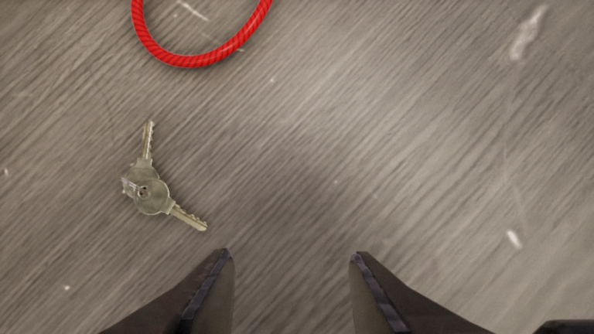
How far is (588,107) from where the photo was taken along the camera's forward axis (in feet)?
0.673

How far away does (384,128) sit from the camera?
0.203m

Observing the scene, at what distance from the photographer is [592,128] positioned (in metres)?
0.204

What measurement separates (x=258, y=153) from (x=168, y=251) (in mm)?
55

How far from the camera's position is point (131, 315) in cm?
9.3

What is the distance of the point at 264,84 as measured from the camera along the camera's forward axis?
0.206m

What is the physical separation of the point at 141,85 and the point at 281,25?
0.067 m

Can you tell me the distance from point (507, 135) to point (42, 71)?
8.07 inches

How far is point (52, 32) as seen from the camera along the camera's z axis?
21.0 cm

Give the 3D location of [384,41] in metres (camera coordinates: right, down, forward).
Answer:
(0.039, -0.056, 0.209)

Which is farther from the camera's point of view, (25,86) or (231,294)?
(25,86)

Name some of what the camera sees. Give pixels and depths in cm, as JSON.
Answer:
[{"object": "silver keys", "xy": [157, 193], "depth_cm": 19.5}, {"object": "red cable lock", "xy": [264, 8], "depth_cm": 20.2}]

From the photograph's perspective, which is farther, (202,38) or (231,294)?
(202,38)

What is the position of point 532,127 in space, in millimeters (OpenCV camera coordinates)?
(102, -17, 204)

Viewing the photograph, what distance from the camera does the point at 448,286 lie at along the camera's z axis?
0.193 metres

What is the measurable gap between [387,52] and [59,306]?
175 millimetres

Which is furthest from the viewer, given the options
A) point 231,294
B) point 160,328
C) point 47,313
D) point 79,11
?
point 79,11

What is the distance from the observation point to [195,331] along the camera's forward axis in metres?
0.094
